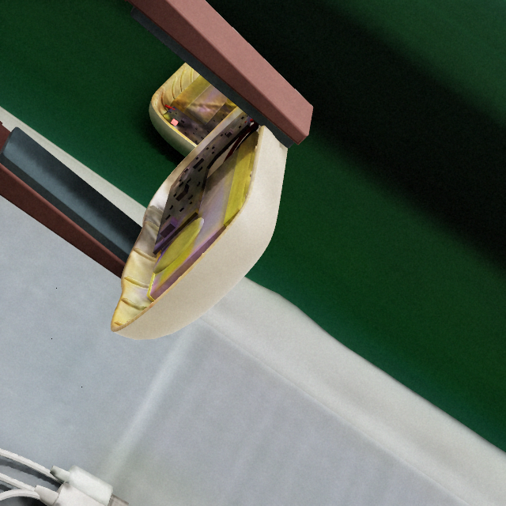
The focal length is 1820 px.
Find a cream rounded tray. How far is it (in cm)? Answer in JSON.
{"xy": [239, 180], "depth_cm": 50.7}
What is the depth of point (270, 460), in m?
0.753
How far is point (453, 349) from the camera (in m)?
0.902
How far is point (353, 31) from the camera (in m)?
1.076
